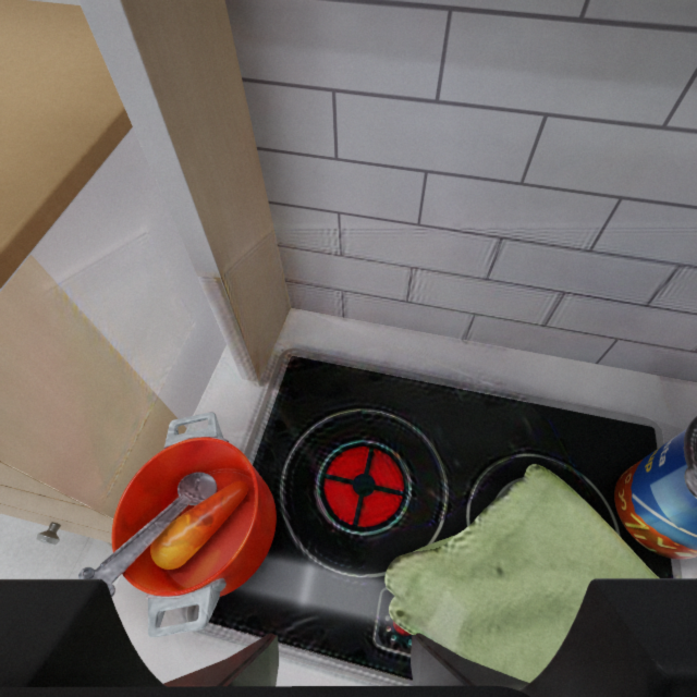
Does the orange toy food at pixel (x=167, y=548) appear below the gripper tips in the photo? No.
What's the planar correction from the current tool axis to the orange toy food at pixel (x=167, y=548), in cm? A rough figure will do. Left: 10cm, then down: 6cm.
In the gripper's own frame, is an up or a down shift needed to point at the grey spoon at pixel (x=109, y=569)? Down.
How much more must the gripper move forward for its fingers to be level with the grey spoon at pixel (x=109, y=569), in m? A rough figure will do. 0.08m.
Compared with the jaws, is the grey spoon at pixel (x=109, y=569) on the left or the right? Left.
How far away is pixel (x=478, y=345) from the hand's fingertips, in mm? 264mm.
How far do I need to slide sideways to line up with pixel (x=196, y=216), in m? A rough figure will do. Left: 0.07m.
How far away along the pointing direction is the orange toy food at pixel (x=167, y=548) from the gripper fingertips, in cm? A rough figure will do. 11cm.
